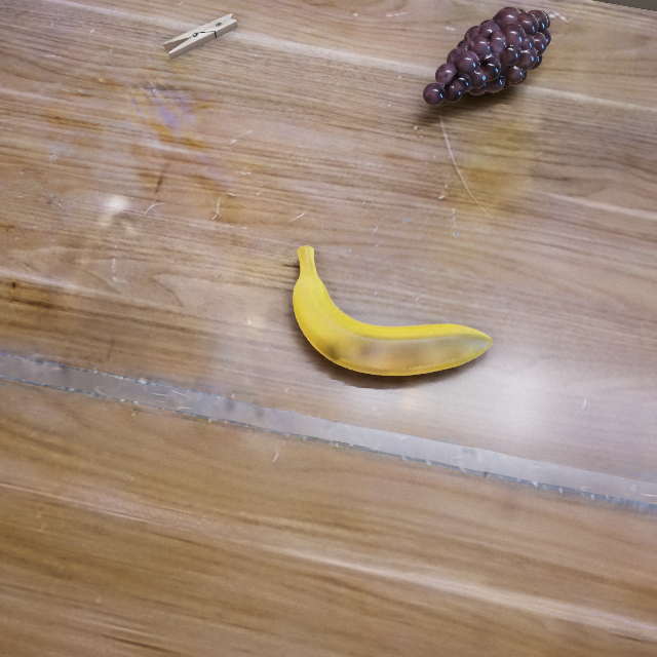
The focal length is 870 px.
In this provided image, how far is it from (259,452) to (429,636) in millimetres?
192

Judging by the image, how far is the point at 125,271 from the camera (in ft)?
2.458

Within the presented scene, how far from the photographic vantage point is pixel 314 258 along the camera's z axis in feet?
2.462

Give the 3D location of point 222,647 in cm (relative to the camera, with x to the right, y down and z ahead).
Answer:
(-7.9, 23.8, 64.7)

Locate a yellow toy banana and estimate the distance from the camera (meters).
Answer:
[411, 353], 0.682 meters

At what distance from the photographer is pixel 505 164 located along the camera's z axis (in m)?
0.778

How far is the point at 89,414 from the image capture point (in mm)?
708

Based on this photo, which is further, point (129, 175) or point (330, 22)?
point (330, 22)

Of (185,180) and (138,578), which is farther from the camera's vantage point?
(185,180)

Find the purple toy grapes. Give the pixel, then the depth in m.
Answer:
(516, 34), 0.745 m

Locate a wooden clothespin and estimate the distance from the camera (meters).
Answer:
(189, 39), 0.816 meters

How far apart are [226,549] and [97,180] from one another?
348 millimetres

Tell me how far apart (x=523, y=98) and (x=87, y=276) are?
426 mm

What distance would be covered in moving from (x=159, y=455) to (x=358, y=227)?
258 mm

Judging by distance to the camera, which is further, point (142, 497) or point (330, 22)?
point (330, 22)

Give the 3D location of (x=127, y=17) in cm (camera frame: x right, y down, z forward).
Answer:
(-19.4, -30.0, 83.7)

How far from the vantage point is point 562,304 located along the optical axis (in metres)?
0.733

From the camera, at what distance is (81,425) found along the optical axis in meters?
0.705

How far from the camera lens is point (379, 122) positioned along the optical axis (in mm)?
794

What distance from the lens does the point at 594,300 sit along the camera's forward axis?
0.734 m
